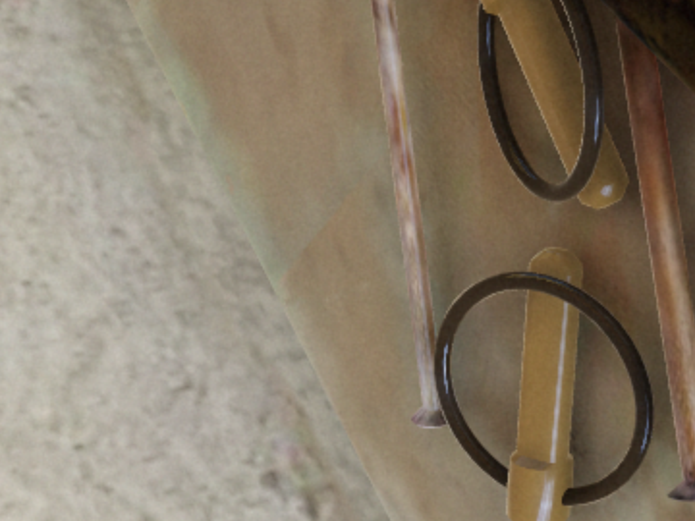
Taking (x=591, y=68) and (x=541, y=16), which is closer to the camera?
(x=591, y=68)

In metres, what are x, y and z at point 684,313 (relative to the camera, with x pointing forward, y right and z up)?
(0.323, 0.060, -0.009)

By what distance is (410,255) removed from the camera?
0.374 metres

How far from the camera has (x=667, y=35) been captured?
0.971ft

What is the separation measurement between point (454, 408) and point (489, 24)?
7.7cm

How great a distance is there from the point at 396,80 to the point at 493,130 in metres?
0.022

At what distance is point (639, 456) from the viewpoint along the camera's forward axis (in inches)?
13.49

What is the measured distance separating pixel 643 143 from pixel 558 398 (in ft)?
0.187

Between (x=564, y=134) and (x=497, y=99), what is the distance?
0.028 metres

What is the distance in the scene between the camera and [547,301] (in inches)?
13.67

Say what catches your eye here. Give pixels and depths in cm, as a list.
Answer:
- long nail (674, 327): 32.3 cm

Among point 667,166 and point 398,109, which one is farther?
point 398,109

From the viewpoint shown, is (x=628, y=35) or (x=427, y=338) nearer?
(x=628, y=35)

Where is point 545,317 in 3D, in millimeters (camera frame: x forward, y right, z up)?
(348, 38, -11)

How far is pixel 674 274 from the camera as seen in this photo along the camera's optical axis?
0.322 metres

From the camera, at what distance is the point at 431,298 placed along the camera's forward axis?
37.9cm

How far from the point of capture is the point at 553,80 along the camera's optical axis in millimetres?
333

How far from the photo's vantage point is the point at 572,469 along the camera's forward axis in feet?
1.176
